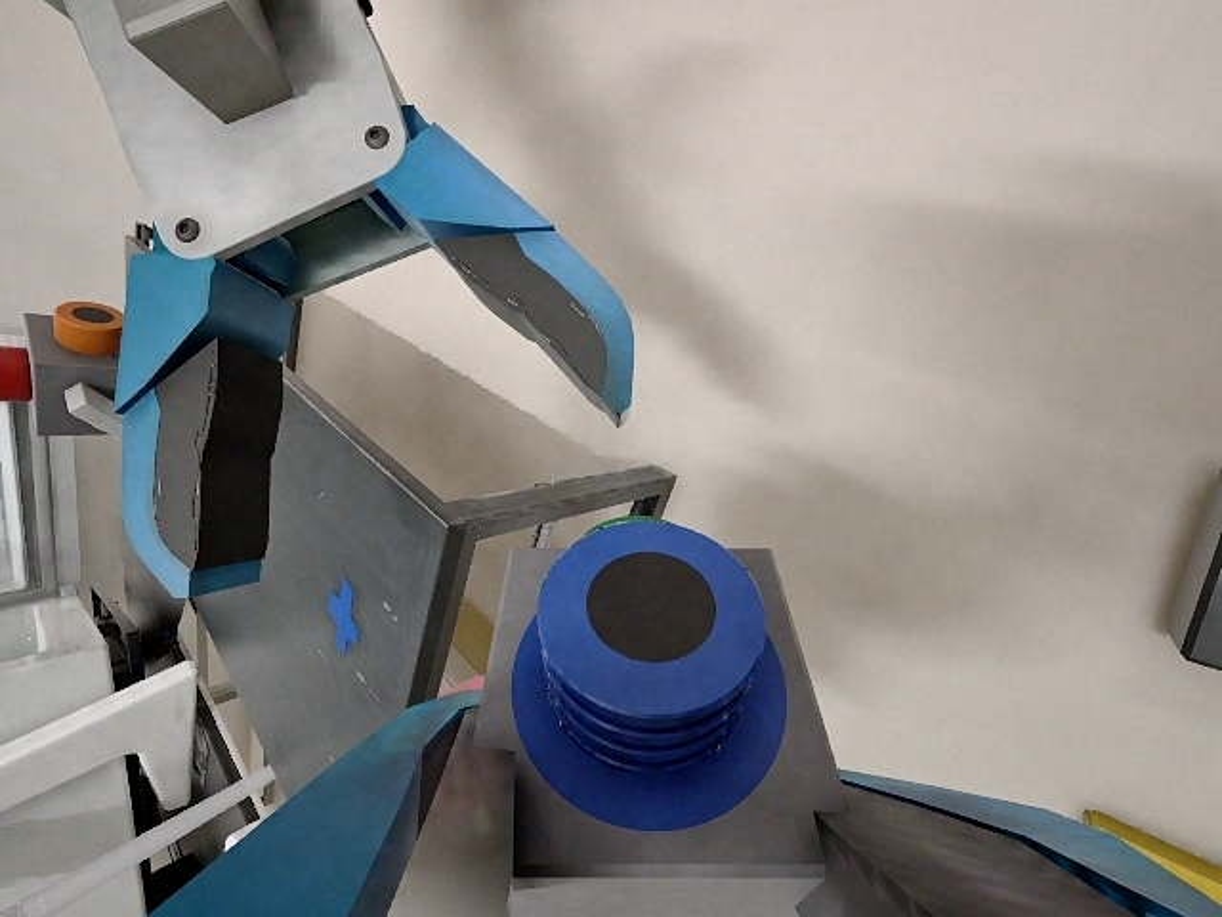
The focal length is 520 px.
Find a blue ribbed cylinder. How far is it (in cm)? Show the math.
Location: (631, 633)
Endpoints: (603, 765), (682, 527)
Size in pixels = sqrt((682 - 603)^2 + (765 - 527)^2) = 251 px
Actual size ≈ 4.7 cm
Distance = focal length * actual size / size in pixels = 520 * 4.7 / 251 = 9.7 cm
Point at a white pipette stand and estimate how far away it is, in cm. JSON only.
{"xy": [67, 753], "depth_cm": 37.6}
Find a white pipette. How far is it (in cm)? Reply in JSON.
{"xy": [52, 895], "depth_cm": 27.9}
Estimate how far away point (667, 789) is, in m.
0.094
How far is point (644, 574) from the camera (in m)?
0.101
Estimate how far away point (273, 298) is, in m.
0.153
